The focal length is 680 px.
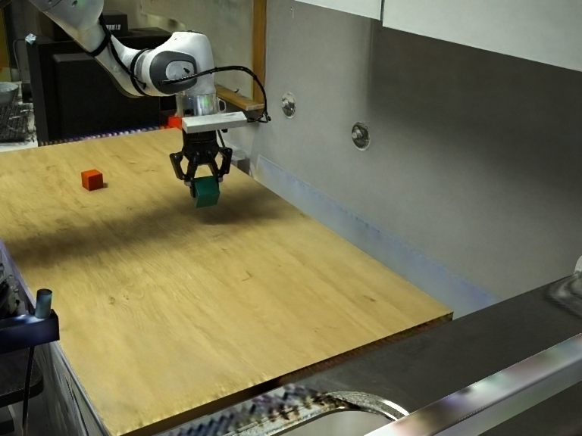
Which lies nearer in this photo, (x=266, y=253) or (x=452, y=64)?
(x=266, y=253)

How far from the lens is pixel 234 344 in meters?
1.134

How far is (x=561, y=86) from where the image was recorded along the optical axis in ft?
4.573

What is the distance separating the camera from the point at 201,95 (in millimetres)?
1447

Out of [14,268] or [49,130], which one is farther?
[49,130]

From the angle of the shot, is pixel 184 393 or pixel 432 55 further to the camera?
pixel 432 55

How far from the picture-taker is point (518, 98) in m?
1.486

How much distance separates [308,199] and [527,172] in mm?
877

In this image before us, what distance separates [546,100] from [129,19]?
2217 millimetres

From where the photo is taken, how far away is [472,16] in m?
1.159

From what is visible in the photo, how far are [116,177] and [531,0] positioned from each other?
44.28 inches

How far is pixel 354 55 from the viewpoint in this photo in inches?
74.91

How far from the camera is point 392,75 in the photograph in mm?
1795

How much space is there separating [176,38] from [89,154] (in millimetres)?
640

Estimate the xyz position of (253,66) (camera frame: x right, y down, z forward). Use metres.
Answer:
(-0.127, -0.513, 2.311)

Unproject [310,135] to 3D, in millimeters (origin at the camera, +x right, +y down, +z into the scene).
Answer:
(61, -261, 2160)

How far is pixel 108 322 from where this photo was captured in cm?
117.7
